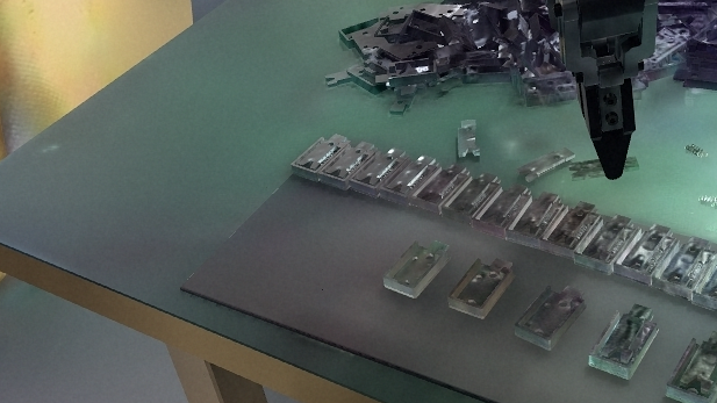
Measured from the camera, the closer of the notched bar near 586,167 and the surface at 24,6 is the notched bar near 586,167.
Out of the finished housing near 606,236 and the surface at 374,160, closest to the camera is the finished housing near 606,236.
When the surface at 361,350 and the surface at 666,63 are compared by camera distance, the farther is the surface at 666,63.
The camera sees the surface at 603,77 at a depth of 0.415 meters.
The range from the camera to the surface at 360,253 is 0.501 meters.
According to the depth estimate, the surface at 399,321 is 0.461 meters from the camera.
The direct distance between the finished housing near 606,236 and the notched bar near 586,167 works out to 0.034 meters.
